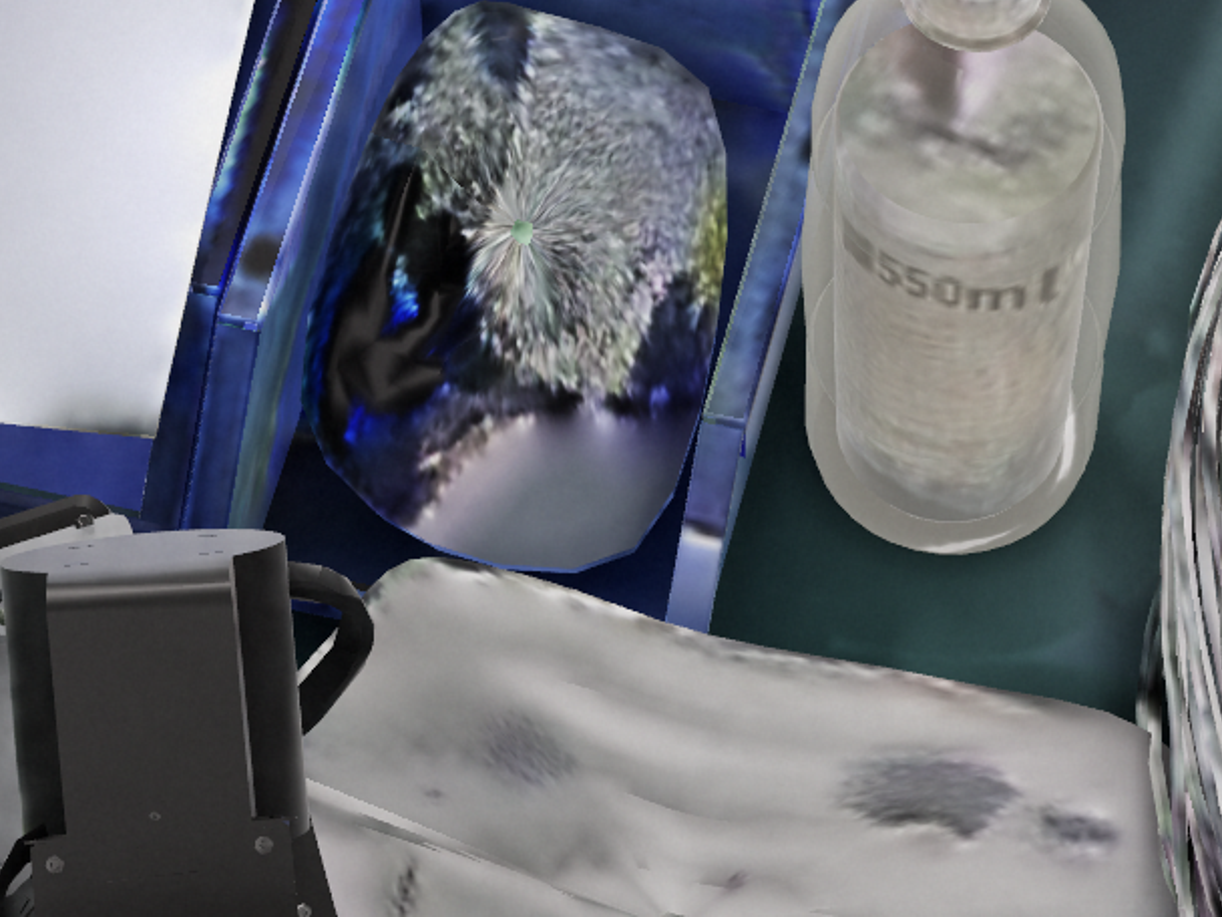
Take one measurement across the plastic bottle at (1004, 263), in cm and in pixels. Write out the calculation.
Physical size ≈ 7.3 cm
Edge pixels: (802, 249), (1119, 271)
Size in pixels = √((1119 - 802)² + (271 - 249)²) = 318 px
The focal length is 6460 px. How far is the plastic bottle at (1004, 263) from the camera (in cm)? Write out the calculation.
Distance = focal length · physical size / size in pixels = 6460 · 7.3 / 318 = 148.3 cm
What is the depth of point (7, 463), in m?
1.557
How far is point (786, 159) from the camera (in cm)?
151.7
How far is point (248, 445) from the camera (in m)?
1.509
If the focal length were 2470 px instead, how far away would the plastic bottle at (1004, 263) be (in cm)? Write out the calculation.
Distance = focal length · physical size / size in pixels = 2470 · 7.3 / 318 = 56.7 cm
